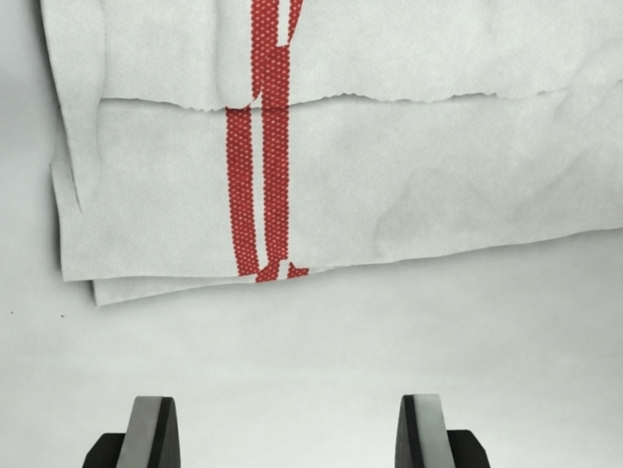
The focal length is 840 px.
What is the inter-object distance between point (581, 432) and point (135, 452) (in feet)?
1.332

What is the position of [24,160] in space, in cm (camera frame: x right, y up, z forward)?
(-10.4, 2.7, 30.3)

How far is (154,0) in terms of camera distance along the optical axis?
0.285 meters

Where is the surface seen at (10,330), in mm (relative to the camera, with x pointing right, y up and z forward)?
(-119, -38, 330)

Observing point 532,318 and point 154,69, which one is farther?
point 532,318

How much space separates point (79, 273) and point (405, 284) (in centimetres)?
15.0

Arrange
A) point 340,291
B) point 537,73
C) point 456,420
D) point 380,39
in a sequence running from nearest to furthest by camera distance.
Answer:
point 380,39
point 537,73
point 340,291
point 456,420

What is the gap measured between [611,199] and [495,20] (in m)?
0.119

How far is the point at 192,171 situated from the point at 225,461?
156 mm

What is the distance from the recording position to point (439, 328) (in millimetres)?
413

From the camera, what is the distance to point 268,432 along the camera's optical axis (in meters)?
0.403

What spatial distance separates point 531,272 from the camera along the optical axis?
1.371 feet

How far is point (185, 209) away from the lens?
0.324 metres

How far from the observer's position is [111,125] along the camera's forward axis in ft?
0.989

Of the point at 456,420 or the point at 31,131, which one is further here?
the point at 456,420

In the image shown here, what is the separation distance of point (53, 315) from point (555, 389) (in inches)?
10.81

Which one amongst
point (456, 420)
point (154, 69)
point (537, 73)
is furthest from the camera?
point (456, 420)

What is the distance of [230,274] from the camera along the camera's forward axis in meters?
0.344

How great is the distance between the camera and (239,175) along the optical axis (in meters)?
0.326

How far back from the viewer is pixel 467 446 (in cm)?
14.4

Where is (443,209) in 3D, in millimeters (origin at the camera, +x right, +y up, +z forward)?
(57, 11, 369)

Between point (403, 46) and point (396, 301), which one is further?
point (396, 301)

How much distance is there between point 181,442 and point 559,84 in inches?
9.11
